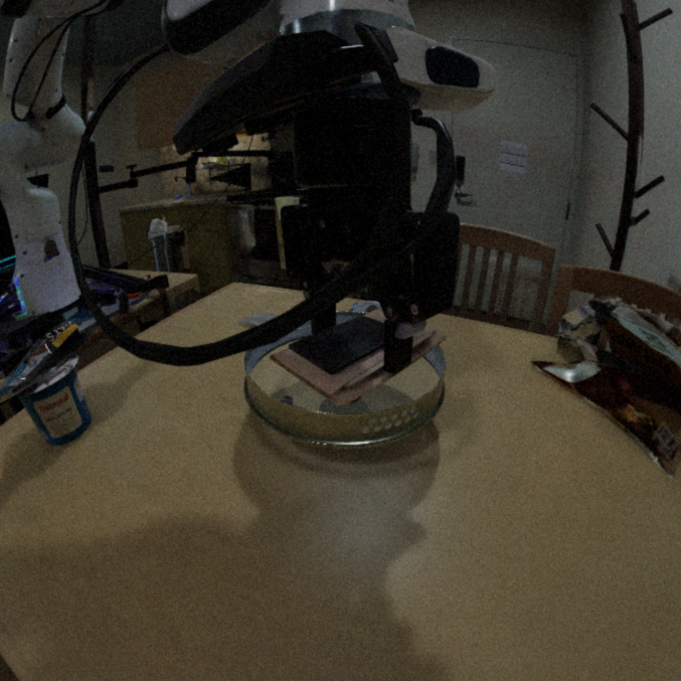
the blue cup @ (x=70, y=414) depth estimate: 31.1 cm
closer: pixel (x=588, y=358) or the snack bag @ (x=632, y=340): The snack bag @ (x=632, y=340)
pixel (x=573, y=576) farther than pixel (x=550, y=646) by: 4.6 cm
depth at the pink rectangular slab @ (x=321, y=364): 22.7 cm
